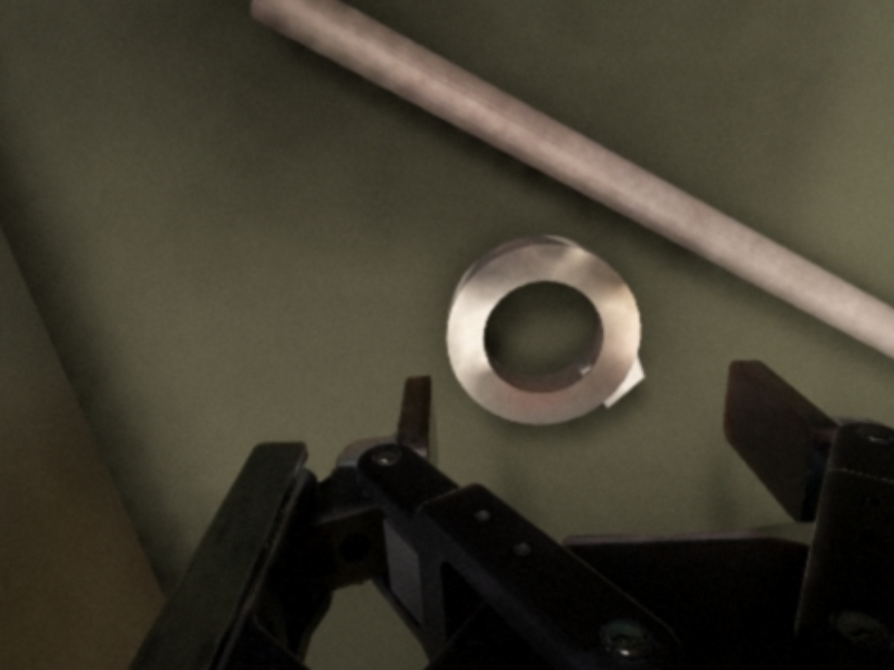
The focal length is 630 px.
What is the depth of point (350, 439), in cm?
25.5
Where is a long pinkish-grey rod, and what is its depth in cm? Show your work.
Pixel: (619, 177)
Opposite edges: (583, 193), (607, 149)
Size in the image = √((607 - 583)² + (193 - 149)²) = 50 px
True size ≈ 1.5 cm
Depth = focal length × true size / size in the image = 630 × 1.5 / 50 = 18.9 cm
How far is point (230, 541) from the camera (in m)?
0.090
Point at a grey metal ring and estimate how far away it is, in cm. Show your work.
Pixel: (604, 378)
Opposite edges: (448, 338), (639, 320)
Size in the image = √((639 - 448)² + (338 - 320)²) = 192 px
True size ≈ 6.5 cm
Depth = focal length × true size / size in the image = 630 × 6.5 / 192 = 21.3 cm
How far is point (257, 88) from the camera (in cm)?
21.1
